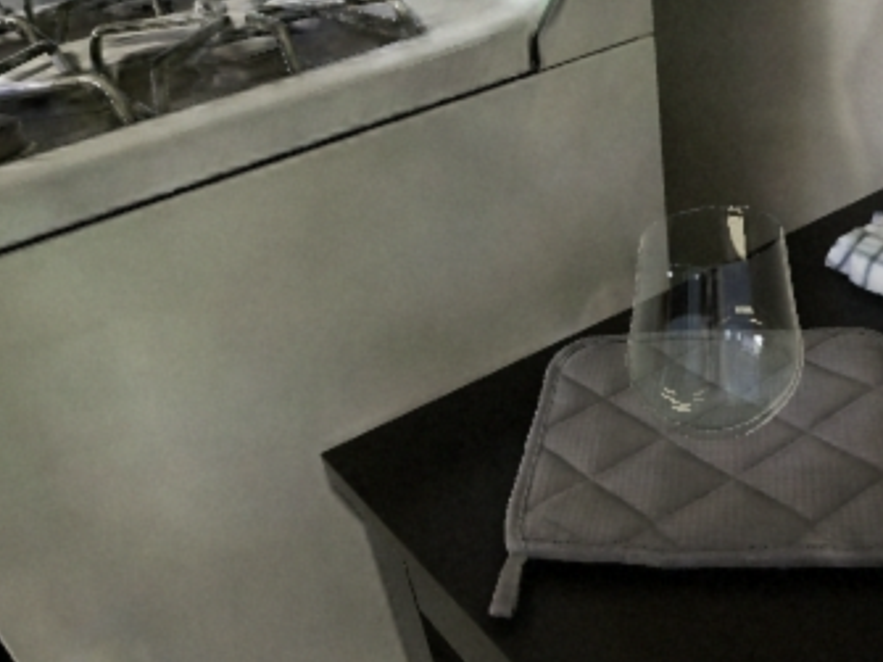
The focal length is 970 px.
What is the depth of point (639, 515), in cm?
48.1
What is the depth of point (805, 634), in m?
0.417
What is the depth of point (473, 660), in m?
0.545
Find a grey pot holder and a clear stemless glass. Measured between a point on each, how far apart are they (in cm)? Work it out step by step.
Grey pot holder: at (805, 483), depth ≈ 47.7 cm
Clear stemless glass: at (694, 315), depth ≈ 45.8 cm
Offset across the image ≈ 9.9 cm
Depth offset = 47.7 - 45.8 = 1.9 cm
Total distance = √(offset across the image² + depth offset²) = √(9.9² + 1.9²) = 10.1 cm
